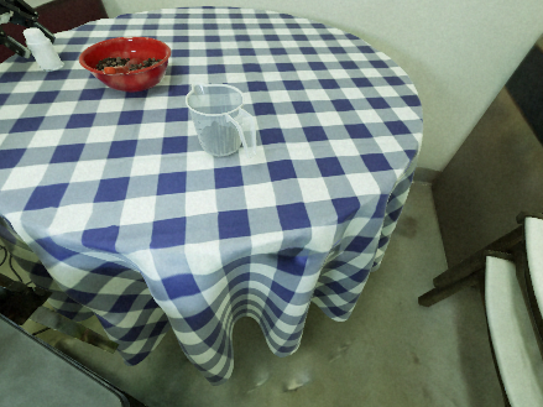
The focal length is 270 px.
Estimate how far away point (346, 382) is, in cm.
88.3
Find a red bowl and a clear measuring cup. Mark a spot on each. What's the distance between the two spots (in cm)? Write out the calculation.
Red bowl: pixel (129, 50), depth ≈ 58.7 cm
Clear measuring cup: pixel (222, 125), depth ≈ 38.7 cm
Offset in the image plane ≈ 32.5 cm
Depth offset = 58.7 − 38.7 = 20.0 cm
Straight-line distance = √(offset in the image plane² + depth offset²) = √(32.5² + 20.0²) = 38.2 cm
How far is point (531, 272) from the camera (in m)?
0.535
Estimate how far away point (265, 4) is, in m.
1.014
